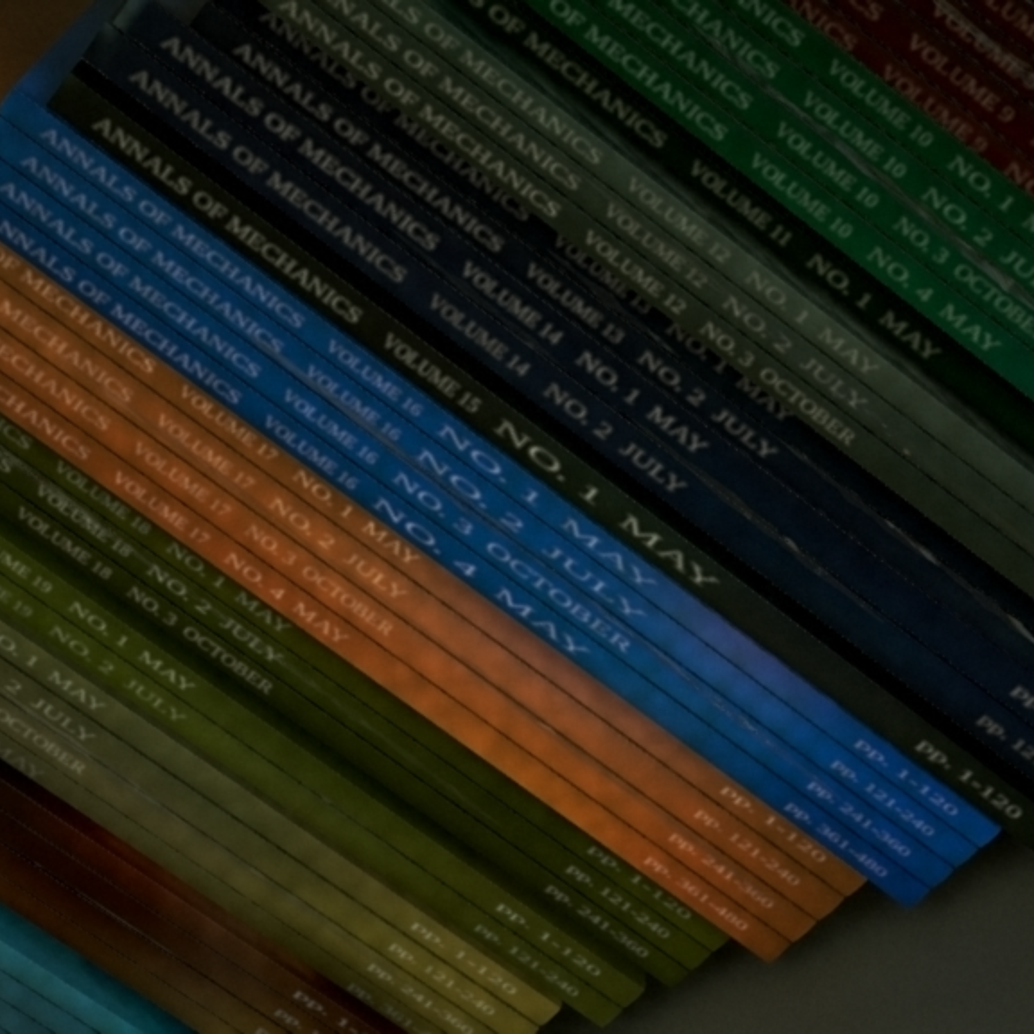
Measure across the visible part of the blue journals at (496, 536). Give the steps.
Physical size: about 20.6 cm
Opposite edges: (16, 84), (835, 856)
Size in pixels = sqrt((835 - 16)^2 + (856 - 84)^2) = 1125 px
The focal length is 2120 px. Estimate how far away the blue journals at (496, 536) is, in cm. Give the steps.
Depth = focal length * physical size / size in pixels = 2120 * 20.6 / 1125 = 38.8 cm
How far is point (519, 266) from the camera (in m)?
0.358
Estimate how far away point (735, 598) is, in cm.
38.2
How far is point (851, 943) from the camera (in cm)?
41.5
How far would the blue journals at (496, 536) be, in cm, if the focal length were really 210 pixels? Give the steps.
Depth = focal length * physical size / size in pixels = 210 * 20.6 / 1125 = 3.8 cm
